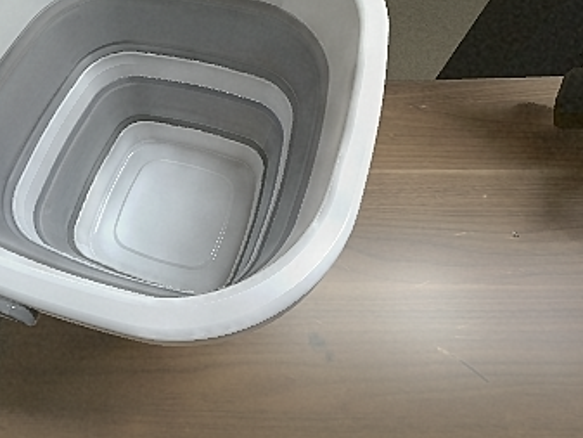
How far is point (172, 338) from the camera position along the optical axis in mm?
132

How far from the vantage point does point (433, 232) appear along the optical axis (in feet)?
1.276

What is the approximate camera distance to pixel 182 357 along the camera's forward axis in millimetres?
315

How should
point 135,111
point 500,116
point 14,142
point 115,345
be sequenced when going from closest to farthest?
1. point 14,142
2. point 115,345
3. point 135,111
4. point 500,116

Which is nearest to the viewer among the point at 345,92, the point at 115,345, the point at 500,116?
the point at 345,92

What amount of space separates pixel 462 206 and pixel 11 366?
410 millimetres

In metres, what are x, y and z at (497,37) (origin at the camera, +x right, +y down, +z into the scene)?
(0.362, -0.348, 0.822)

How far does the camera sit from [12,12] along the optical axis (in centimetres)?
20.1

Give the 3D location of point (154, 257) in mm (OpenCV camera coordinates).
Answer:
(-124, 32, 333)

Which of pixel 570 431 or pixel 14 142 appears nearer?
pixel 14 142

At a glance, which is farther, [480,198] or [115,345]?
[480,198]

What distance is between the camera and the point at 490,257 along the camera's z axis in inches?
15.31

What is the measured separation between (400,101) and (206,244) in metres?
0.253

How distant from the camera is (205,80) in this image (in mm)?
305

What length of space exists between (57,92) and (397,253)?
30.8 cm

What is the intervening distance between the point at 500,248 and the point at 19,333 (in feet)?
1.352

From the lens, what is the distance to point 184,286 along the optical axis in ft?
1.084

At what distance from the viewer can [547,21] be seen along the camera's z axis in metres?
0.719

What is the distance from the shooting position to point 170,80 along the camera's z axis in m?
0.311

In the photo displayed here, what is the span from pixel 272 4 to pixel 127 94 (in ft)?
0.507

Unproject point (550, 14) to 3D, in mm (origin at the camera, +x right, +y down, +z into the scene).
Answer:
(384, -327, 705)

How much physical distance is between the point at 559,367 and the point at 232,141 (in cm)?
30.2
